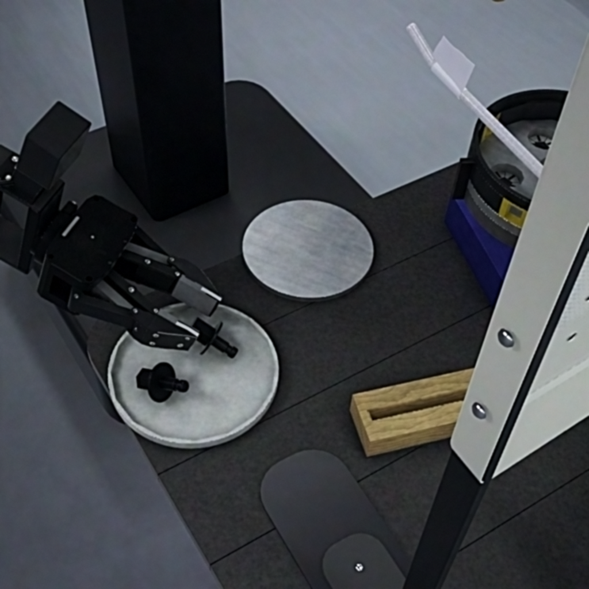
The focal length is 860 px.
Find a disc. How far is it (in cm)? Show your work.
Location: (287, 264)
Endpoints: (242, 251), (373, 251)
Apparent span = 373 - 242 = 131 px
Physical span ≈ 12.3 cm
Depth = focal length × physical span / apparent span = 860 × 12.3 / 131 = 80.7 cm
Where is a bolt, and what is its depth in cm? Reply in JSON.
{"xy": [205, 329], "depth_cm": 72.1}
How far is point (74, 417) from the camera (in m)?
1.47
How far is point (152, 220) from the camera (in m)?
1.48
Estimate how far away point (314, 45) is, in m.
2.17
